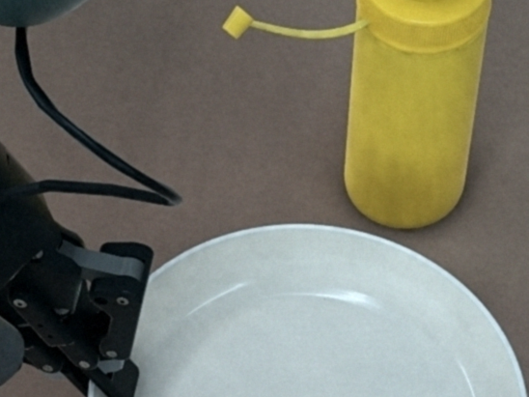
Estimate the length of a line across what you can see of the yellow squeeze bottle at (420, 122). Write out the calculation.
True span ≈ 6.1 cm
Opposite edges: (348, 117), (472, 127)
Apparent span = √((472 - 348)² + (127 - 117)²) = 124 px
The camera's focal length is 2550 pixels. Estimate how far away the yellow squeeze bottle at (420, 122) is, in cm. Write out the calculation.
Depth = focal length × true span / apparent span = 2550 × 6.1 / 124 = 125.4 cm
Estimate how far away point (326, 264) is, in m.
1.211
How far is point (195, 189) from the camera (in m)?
1.317
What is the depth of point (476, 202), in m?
1.303
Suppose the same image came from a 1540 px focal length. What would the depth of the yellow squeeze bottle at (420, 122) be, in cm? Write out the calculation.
Depth = focal length × true span / apparent span = 1540 × 6.1 / 124 = 75.8 cm
